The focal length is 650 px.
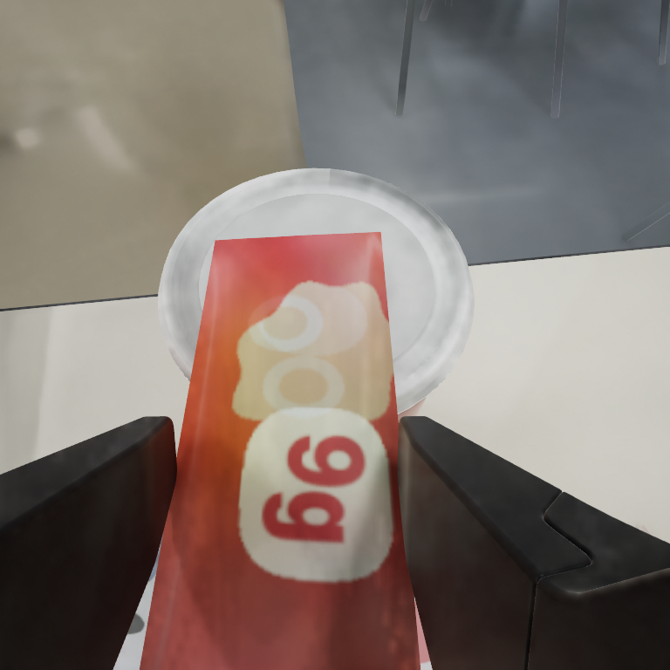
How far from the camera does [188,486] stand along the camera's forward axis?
3.86 inches

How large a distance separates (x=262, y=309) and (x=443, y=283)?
0.297 ft

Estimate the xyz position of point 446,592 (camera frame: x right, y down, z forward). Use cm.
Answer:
(1.2, 2.7, 6.9)

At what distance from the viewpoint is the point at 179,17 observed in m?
0.521

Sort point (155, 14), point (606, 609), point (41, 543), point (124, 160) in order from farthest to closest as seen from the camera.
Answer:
point (124, 160) → point (155, 14) → point (41, 543) → point (606, 609)

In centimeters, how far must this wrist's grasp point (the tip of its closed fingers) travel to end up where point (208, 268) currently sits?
9.7

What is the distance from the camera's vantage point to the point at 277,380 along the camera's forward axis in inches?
3.98

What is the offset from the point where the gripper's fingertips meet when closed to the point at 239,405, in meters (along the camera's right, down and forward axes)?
(-0.007, -0.007, 0.001)

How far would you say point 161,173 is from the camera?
0.636m

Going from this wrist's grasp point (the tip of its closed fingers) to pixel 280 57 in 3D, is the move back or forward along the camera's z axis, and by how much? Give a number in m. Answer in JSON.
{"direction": "forward", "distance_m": 0.463}

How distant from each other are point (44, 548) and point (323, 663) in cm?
4.8

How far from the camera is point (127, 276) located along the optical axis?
713mm

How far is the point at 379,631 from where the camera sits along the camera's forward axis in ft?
0.304

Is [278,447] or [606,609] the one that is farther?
[278,447]

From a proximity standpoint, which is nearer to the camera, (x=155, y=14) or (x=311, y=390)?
(x=311, y=390)

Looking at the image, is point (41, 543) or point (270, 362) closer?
point (41, 543)

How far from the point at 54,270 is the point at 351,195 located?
0.566 meters

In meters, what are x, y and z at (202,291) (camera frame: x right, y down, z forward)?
(-0.037, -0.012, 0.180)

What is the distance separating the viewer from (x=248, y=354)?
103 mm

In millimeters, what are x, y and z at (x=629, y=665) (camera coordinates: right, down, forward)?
(16, 18, 35)

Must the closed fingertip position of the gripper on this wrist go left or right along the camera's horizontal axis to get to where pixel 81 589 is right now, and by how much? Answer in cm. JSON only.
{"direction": "left", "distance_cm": 1.9}

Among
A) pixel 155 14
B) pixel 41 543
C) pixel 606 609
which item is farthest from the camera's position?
pixel 155 14

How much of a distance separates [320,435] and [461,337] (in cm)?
8.3

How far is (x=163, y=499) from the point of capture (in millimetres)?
91

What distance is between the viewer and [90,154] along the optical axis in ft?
1.943
